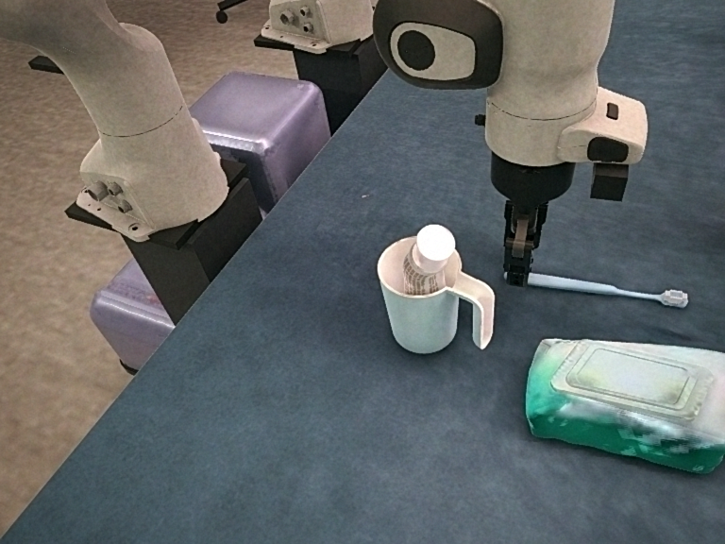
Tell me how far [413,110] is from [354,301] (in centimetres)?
38.1

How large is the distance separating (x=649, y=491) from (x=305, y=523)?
0.960ft

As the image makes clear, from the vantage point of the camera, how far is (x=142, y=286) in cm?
128.9

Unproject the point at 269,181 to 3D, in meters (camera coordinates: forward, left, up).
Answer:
(0.968, 0.150, 0.146)

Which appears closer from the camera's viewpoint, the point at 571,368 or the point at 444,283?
the point at 571,368

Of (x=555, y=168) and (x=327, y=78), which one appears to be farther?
(x=327, y=78)

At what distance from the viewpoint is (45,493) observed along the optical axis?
57.0 cm

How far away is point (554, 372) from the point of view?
1.699ft

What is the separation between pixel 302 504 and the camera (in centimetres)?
53.1

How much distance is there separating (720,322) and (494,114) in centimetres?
32.7

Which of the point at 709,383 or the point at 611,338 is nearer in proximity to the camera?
the point at 709,383

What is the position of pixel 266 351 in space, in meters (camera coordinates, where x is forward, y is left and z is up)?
(0.649, 0.104, -0.086)

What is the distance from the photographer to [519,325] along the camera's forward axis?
63.0cm

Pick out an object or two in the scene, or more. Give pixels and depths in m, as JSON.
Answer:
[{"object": "light blue cup", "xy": [438, 323], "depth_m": 0.578}, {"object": "light blue toothbrush", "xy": [565, 284], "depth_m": 0.648}]

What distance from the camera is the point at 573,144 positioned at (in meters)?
0.482

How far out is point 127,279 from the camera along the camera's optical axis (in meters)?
1.311

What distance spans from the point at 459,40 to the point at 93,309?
1.077m

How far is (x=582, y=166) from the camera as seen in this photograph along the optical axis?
2.578 ft
